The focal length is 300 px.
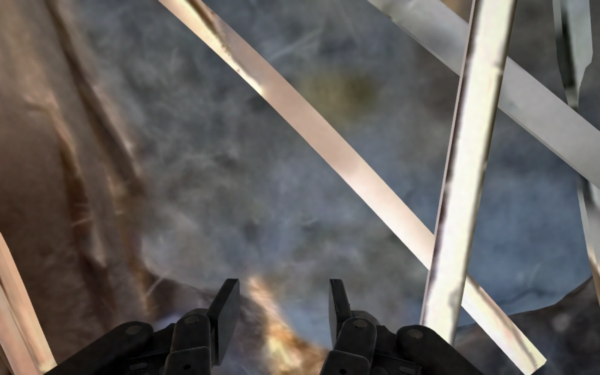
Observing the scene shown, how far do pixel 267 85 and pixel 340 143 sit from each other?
74 millimetres

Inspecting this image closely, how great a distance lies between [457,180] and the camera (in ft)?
0.768

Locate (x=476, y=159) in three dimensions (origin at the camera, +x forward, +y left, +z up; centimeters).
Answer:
(23.1, -13.5, 2.1)

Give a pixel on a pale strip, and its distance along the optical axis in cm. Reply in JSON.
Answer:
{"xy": [573, 34], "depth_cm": 23.3}

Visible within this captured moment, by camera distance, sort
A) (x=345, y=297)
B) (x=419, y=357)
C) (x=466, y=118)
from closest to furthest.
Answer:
(x=419, y=357)
(x=345, y=297)
(x=466, y=118)

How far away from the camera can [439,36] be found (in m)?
0.228

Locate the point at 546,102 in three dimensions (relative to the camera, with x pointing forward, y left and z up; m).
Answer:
(0.229, -0.187, 0.064)

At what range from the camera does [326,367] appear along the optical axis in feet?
0.271

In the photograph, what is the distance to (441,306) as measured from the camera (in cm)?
24.8

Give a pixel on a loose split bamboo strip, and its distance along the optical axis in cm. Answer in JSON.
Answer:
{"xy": [379, 197], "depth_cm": 24.2}

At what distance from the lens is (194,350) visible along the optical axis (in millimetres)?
89

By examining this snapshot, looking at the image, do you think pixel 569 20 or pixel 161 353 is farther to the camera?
pixel 569 20

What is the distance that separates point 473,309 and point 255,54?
27.3cm

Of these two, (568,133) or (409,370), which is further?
(568,133)

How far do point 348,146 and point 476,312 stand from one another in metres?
0.175

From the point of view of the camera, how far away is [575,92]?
0.776 feet

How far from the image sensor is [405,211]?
0.243m

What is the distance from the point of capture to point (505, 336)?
253mm

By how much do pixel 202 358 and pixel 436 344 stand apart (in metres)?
0.073
